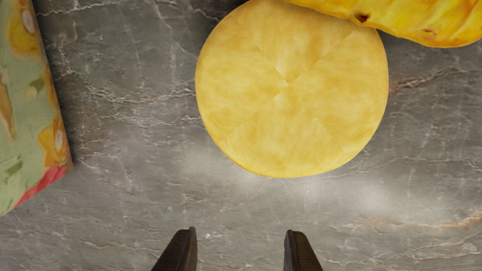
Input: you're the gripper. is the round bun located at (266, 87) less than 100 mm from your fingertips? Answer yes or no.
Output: Yes
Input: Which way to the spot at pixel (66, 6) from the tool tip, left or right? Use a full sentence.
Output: To bring the tool in line with the spot at pixel (66, 6), nudge it left.
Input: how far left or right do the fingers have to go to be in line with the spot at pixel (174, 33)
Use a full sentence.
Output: I need to move sideways to line up with the spot at pixel (174, 33), and the move is 45 mm left.
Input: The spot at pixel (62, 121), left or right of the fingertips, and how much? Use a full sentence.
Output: With respect to the gripper tips, the lateral displacement of the spot at pixel (62, 121) is 135 mm left.
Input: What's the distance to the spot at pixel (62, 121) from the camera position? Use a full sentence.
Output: The camera depth at the spot at pixel (62, 121) is 230 mm.
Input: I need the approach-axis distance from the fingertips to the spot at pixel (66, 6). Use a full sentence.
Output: The along-axis distance from the fingertips to the spot at pixel (66, 6) works out to 142 mm.
